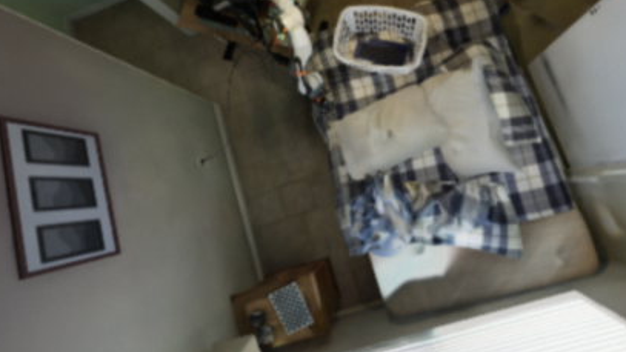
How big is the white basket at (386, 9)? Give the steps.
True span ≈ 60.8 cm
Edges: (335, 31), (425, 46)
Apparent span = √((425 - 335)² + (46 - 31)²) = 91 px
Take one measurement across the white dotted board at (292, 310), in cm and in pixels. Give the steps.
True span ≈ 30.1 cm
Edges: (281, 288), (301, 328)
Apparent span = √((301 - 281)² + (328 - 288)²) = 45 px
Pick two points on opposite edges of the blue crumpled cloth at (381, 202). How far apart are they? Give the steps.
True span ≈ 57.2 cm
Edges: (381, 171), (381, 256)
Apparent span = 256 - 171 = 85 px
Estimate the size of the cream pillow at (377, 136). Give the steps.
True span ≈ 67.4 cm
Edges: (343, 152), (435, 111)
Apparent span = √((435 - 343)² + (152 - 111)²) = 101 px
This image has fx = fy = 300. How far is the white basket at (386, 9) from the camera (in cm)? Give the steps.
Depth = focal length × true span / apparent span = 300 × 60.8 / 91 = 200.4 cm
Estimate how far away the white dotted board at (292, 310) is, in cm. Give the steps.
Depth = focal length × true span / apparent span = 300 × 30.1 / 45 = 200.7 cm
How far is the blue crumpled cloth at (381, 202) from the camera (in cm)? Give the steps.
Depth = focal length × true span / apparent span = 300 × 57.2 / 85 = 201.9 cm
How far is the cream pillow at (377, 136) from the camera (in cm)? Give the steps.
Depth = focal length × true span / apparent span = 300 × 67.4 / 101 = 200.2 cm
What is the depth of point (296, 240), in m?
2.84
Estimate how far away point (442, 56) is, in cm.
212.7
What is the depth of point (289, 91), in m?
3.02
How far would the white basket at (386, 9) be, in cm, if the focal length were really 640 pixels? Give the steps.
Depth = focal length × true span / apparent span = 640 × 60.8 / 91 = 427.6 cm
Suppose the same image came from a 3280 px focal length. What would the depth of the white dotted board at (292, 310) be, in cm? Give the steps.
Depth = focal length × true span / apparent span = 3280 × 30.1 / 45 = 2194.0 cm
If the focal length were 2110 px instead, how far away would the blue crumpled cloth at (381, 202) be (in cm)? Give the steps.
Depth = focal length × true span / apparent span = 2110 × 57.2 / 85 = 1419.9 cm
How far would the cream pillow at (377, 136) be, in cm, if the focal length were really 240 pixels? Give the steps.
Depth = focal length × true span / apparent span = 240 × 67.4 / 101 = 160.2 cm
